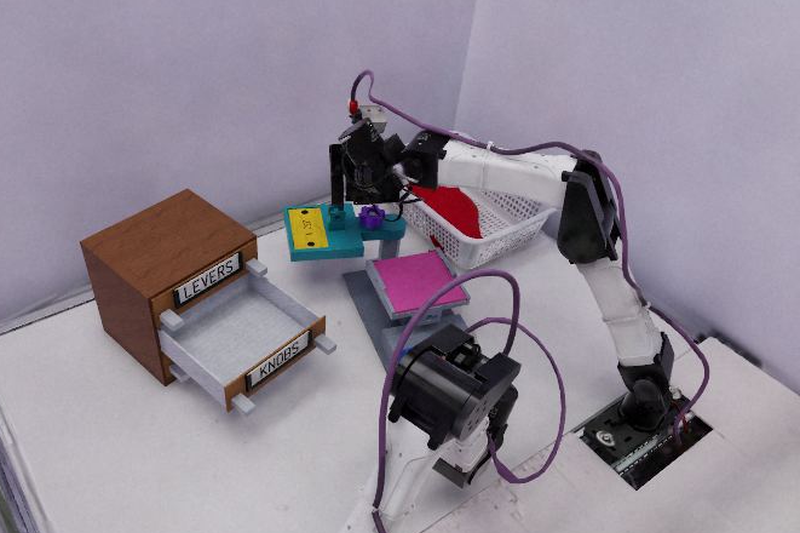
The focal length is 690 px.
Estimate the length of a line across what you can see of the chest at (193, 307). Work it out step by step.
Real size ≈ 27.4 cm
Endpoints: (135, 358), (257, 252)
Apparent size = √((257 − 135)² + (358 − 252)²) = 162 px
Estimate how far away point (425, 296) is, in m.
1.184
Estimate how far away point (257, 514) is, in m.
1.000
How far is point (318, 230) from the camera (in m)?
1.256
